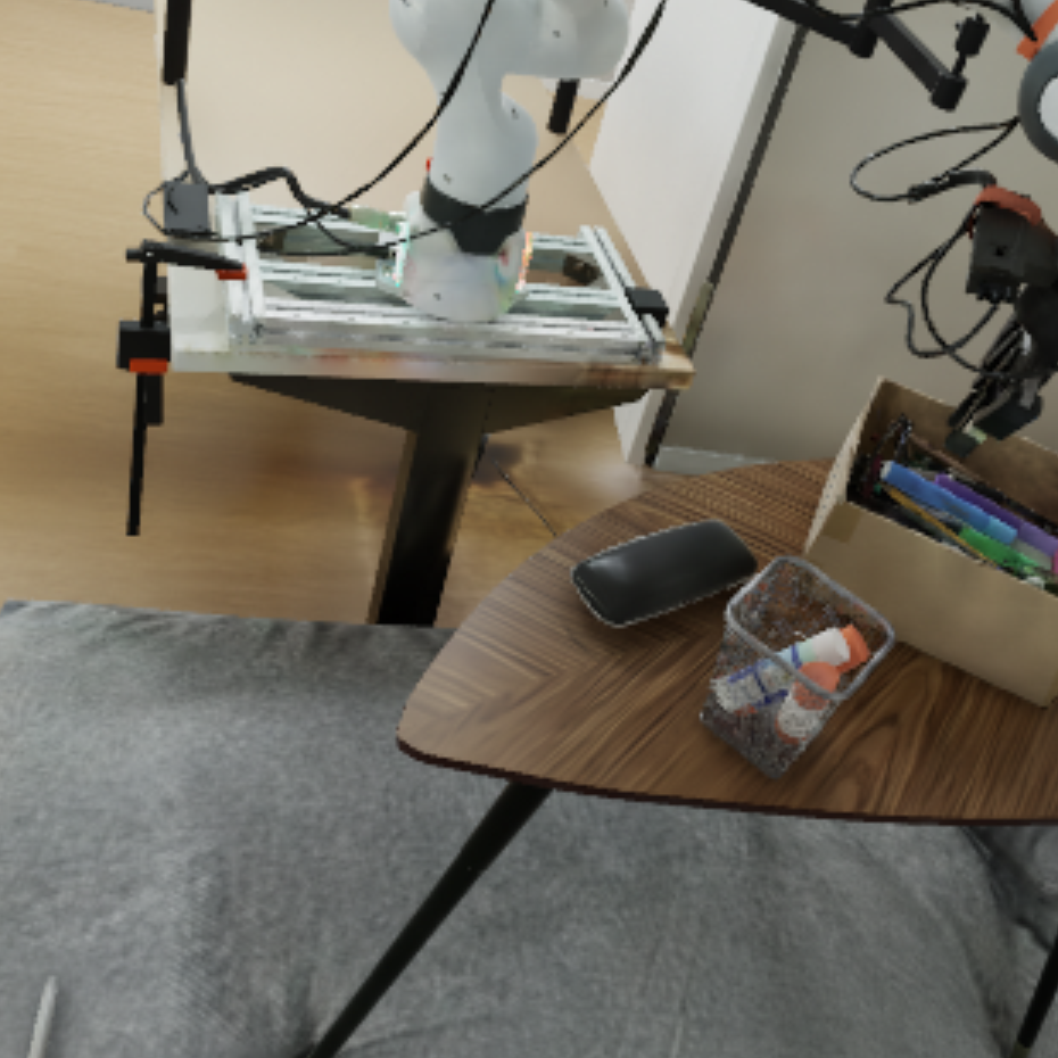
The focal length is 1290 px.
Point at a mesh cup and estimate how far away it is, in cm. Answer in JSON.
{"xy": [759, 735], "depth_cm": 87.6}
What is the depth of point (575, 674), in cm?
91.0
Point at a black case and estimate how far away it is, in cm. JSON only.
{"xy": [653, 568], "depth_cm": 96.6}
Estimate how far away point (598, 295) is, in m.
1.619
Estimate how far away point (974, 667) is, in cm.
102.9
